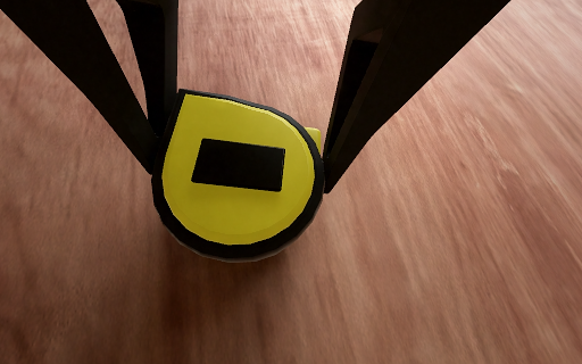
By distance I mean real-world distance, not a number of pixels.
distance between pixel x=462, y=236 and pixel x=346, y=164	0.094 metres
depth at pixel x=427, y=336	0.100 metres
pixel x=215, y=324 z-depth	0.094 metres
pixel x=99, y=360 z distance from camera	0.086 metres
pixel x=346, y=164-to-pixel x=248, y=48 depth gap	0.081 metres
